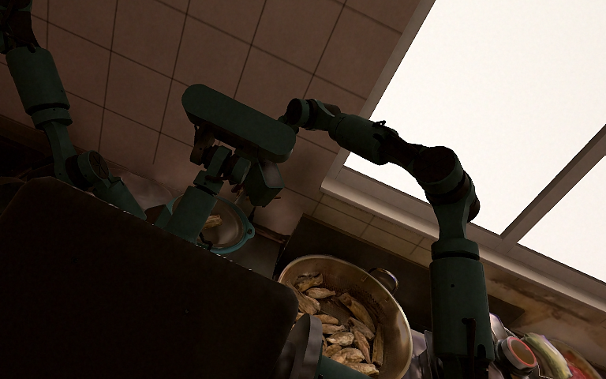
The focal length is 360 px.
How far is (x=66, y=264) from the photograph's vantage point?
33.8 cm

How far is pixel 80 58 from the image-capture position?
90.8 cm

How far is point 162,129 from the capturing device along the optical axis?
978 mm

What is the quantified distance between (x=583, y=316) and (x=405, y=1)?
1077 millimetres

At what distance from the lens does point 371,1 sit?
761mm

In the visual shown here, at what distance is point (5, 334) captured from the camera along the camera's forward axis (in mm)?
320

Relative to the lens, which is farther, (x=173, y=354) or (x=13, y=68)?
(x=13, y=68)

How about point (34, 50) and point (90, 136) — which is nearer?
point (34, 50)

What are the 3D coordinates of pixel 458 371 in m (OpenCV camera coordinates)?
(0.171, 0.201, 0.400)

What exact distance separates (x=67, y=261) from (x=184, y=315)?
12.0 cm

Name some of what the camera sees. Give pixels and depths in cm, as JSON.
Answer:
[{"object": "fish", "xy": [340, 355], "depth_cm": 84.5}]

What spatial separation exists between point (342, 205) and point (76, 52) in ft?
2.590

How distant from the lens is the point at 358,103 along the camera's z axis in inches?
34.37

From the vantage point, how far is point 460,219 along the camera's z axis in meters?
0.486

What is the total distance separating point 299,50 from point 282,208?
0.443 m

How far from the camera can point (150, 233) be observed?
0.357 meters

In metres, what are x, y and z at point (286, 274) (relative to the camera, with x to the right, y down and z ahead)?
(-0.042, 0.212, 0.904)

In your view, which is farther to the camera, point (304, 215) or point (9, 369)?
point (304, 215)
